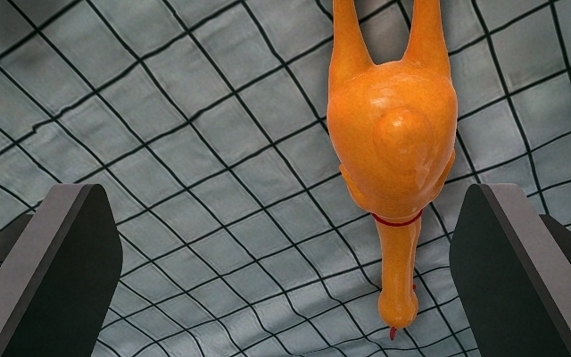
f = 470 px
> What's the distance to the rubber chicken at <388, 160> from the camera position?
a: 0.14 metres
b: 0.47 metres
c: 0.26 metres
c
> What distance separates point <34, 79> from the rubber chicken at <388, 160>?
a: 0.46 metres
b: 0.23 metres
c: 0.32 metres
b
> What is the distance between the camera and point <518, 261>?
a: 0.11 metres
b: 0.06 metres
b
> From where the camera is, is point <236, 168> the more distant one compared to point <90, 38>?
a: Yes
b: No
a
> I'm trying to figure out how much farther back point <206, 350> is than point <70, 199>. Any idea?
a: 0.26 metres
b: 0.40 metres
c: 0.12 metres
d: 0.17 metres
b
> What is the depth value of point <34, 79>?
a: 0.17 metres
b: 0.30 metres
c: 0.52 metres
b
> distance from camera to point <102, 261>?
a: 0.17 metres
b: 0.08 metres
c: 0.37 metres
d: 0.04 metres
b
